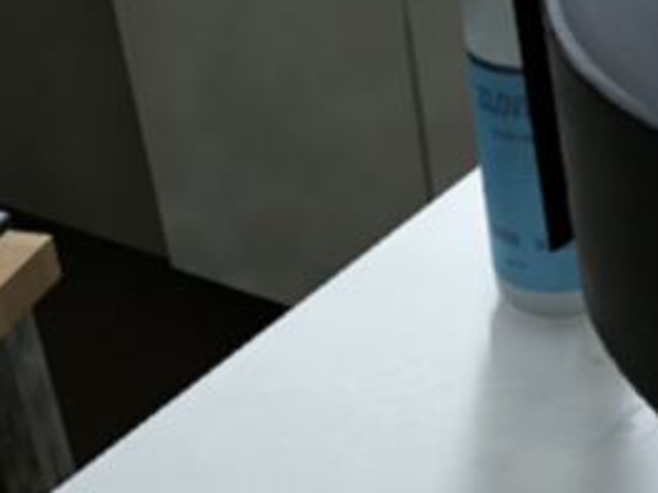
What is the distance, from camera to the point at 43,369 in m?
1.012

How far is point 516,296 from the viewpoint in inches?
30.73

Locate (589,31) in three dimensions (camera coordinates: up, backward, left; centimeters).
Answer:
(2.9, -22.8, -3.5)

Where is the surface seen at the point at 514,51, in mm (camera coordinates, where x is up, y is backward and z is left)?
(82, -708, -78)

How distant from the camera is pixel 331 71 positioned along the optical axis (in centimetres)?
182.7

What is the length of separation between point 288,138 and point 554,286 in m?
1.179

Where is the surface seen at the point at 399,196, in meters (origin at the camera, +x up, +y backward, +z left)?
(0.055, -1.858, -0.077)

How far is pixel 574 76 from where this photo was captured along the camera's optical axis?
0.221 meters

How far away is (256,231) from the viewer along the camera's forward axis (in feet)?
6.729

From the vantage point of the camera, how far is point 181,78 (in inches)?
78.65

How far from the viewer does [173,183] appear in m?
2.110

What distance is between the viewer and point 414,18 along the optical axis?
1.711m

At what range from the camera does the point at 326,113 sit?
1.866 metres
